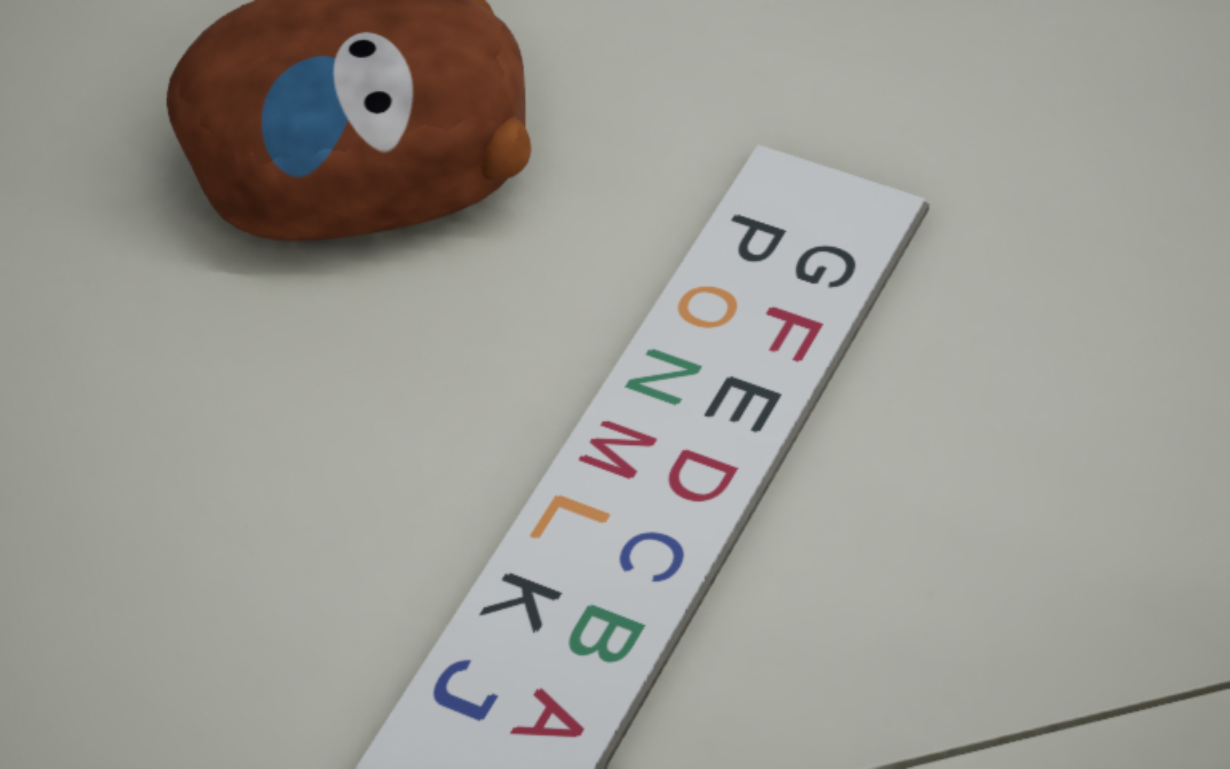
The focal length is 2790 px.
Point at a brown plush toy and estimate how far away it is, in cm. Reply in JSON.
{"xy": [284, 132], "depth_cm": 74.0}
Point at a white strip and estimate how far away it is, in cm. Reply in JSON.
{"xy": [577, 686], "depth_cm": 67.0}
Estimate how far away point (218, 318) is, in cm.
75.6
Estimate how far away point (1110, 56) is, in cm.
81.3
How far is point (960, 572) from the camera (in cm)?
69.4
